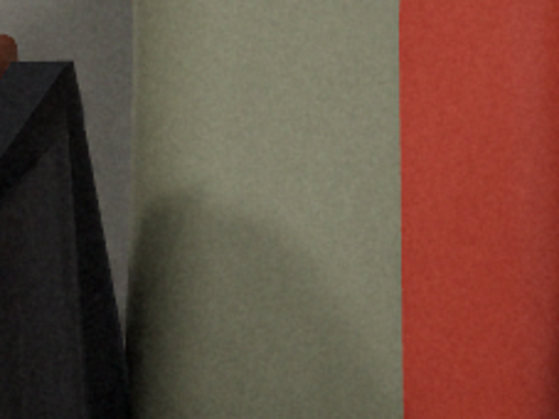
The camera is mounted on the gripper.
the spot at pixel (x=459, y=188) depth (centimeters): 6.6
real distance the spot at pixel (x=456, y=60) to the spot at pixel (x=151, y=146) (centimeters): 1.1
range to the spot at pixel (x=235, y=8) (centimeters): 6.9
